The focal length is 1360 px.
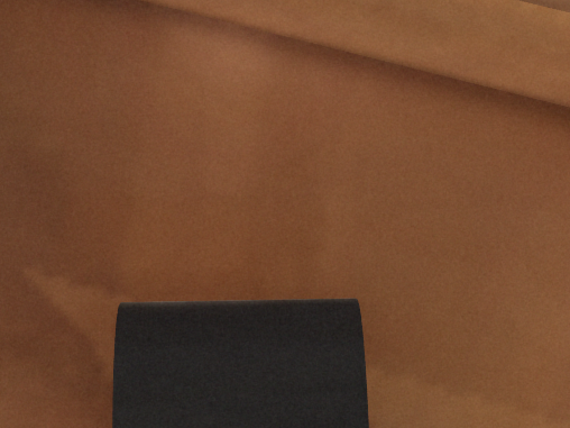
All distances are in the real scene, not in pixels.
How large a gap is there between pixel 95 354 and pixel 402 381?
54 mm

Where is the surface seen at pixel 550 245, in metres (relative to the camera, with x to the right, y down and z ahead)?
(0.046, 0.006, 0.239)

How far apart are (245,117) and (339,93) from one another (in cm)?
1.7

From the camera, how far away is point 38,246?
0.240 metres

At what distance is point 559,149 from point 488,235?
0.019m

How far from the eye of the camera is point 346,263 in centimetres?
23.9

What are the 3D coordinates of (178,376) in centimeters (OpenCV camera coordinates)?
(-1.3, 2.0, 16.7)

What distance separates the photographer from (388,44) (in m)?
0.220

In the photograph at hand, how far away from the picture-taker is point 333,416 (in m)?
0.165

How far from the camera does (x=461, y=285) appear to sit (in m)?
0.238

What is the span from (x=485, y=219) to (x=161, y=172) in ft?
0.189

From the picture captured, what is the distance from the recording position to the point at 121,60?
0.241m

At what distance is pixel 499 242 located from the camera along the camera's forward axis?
239 mm

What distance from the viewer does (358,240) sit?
9.41 inches

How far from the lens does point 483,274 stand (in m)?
0.238

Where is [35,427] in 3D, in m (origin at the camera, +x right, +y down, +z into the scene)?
(-0.044, 0.038, 0.238)

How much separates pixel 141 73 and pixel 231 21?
0.018 metres

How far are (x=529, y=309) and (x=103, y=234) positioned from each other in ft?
0.249
